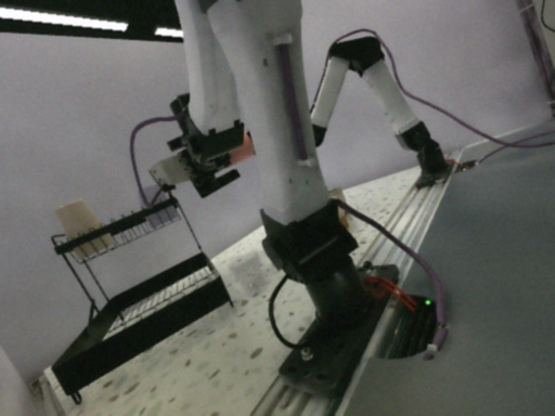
1. From this vantage point, how far off is the black dish rack at 92,366? In m, please.
0.408 metres
2. Which object lies further away from the lens, point 546,70 or the clear cup at 250,275?
Point 546,70
3. What's the distance between the black dish rack at 92,366 and point 123,339? In m, please.
0.053 metres
4. From this vantage point, how far off is point 123,339? In m, please.
0.424 metres
5. Relative to the camera, is point 448,311 farther off than point 172,144? True or false?
False
6. Using depth, how far is the clear cup at 250,275 from point 172,144? In m, please.
0.320 metres
